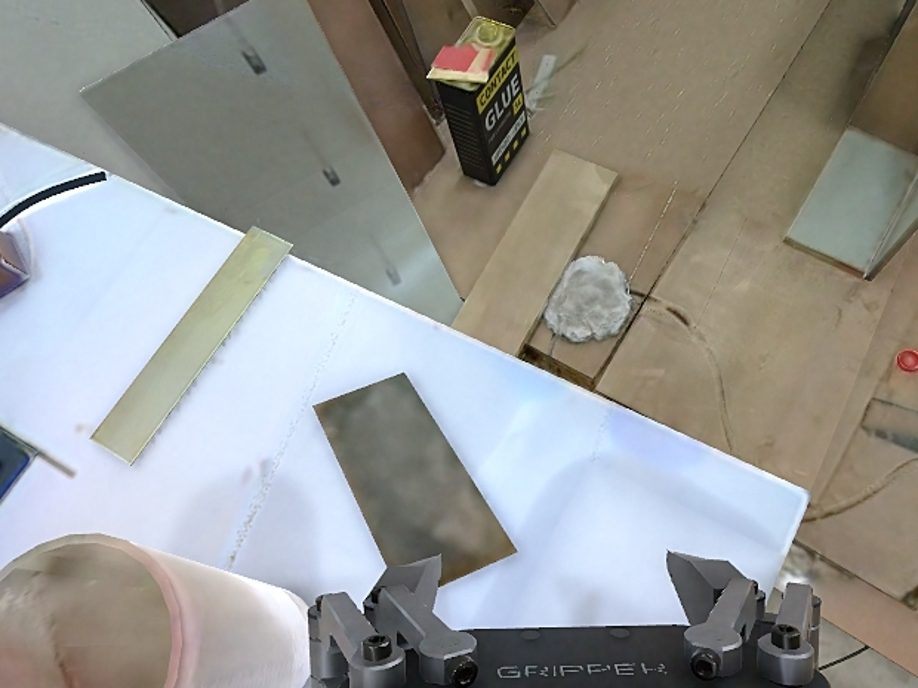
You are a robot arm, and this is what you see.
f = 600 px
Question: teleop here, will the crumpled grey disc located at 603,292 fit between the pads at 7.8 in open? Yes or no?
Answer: yes

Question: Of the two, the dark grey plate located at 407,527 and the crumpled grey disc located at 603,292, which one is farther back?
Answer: crumpled grey disc

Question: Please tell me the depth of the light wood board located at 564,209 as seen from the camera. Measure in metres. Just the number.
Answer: 1.218

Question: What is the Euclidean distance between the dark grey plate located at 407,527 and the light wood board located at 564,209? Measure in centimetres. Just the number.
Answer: 104.6

